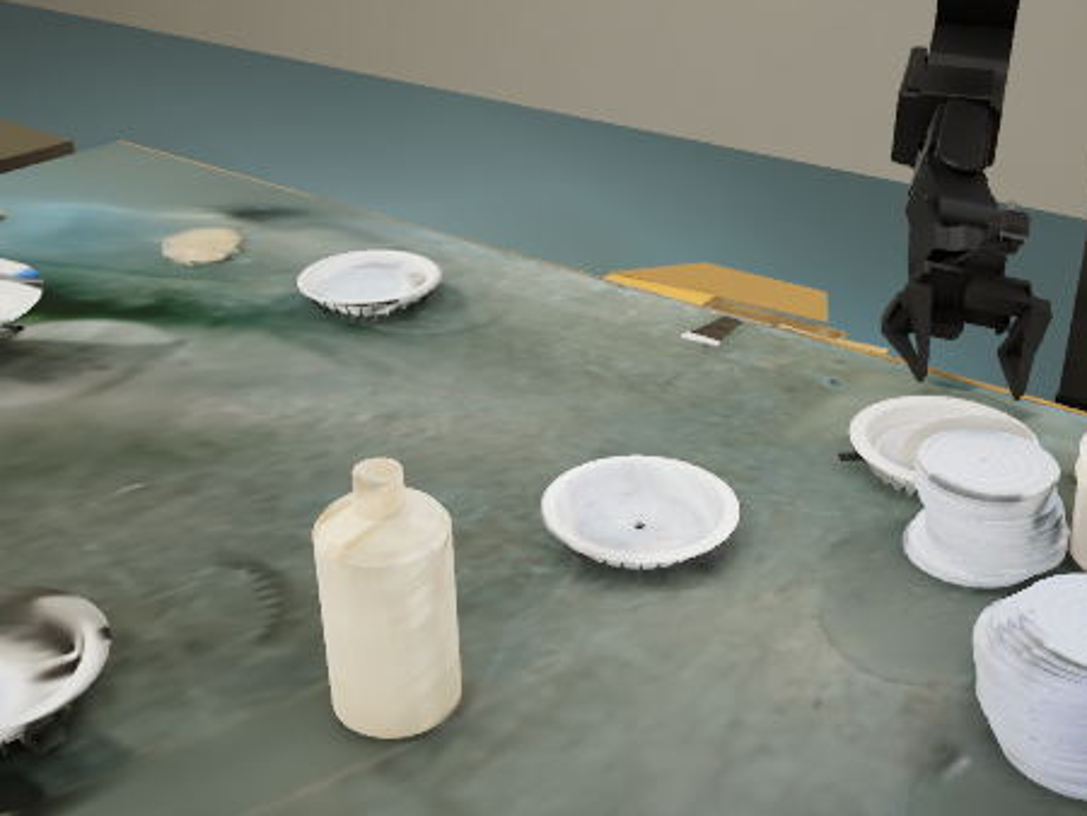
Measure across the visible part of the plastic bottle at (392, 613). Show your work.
Physical size ≈ 8.8 cm
Endpoints: (323, 620), (456, 608)
Size in pixels = sqrt((456 - 323)^2 + (620 - 608)^2) = 134 px
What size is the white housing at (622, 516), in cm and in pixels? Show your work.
Physical size ≈ 16.3 cm
Endpoints: (541, 516), (738, 516)
Size in pixels = 738 - 541 = 197 px
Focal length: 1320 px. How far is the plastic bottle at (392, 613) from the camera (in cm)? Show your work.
Distance = focal length * physical size / size in pixels = 1320 * 8.8 / 134 = 86.7 cm
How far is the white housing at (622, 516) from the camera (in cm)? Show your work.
Distance = focal length * physical size / size in pixels = 1320 * 16.3 / 197 = 109.2 cm
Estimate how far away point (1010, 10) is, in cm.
141.8
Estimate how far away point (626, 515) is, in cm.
113.7
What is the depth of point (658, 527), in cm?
112.0
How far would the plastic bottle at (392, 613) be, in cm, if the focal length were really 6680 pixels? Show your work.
Distance = focal length * physical size / size in pixels = 6680 * 8.8 / 134 = 438.7 cm
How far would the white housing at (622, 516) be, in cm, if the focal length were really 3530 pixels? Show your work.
Distance = focal length * physical size / size in pixels = 3530 * 16.3 / 197 = 292.1 cm
